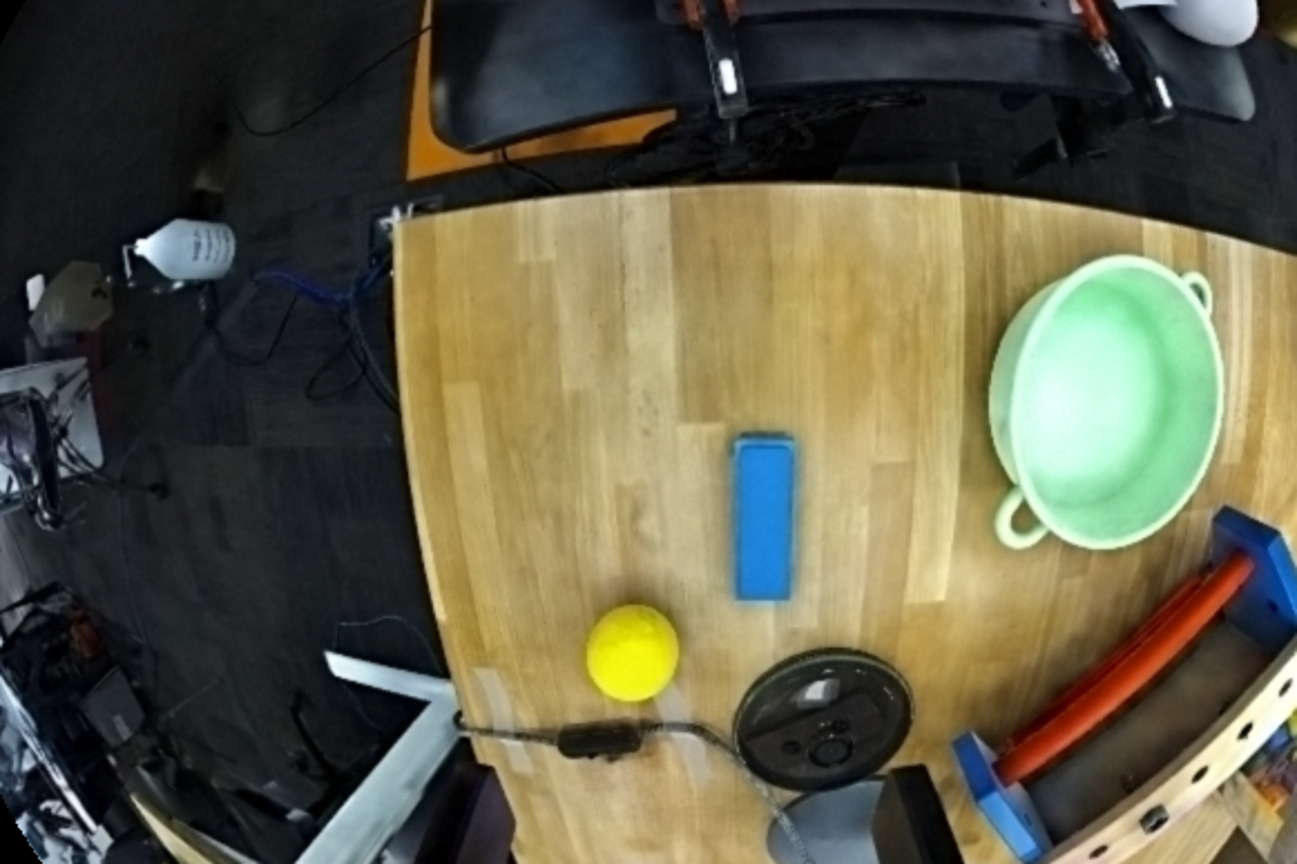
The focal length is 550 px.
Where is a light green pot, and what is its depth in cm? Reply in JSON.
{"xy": [1110, 336], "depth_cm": 26.5}
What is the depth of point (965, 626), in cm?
30.7
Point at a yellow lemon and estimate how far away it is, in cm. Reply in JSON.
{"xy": [637, 653], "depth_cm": 27.6}
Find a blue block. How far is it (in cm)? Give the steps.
Location: (769, 565)
Opposite edges: (736, 519), (792, 519)
Apparent size = 792 - 736 = 56 px
Real size ≈ 3.0 cm
Distance from the camera = focal length × real size / apparent size = 550 × 3.0 / 56 = 29.5 cm
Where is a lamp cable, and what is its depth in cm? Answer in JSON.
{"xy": [577, 744], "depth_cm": 33.1}
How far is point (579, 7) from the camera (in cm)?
26.2
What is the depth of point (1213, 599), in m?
0.220
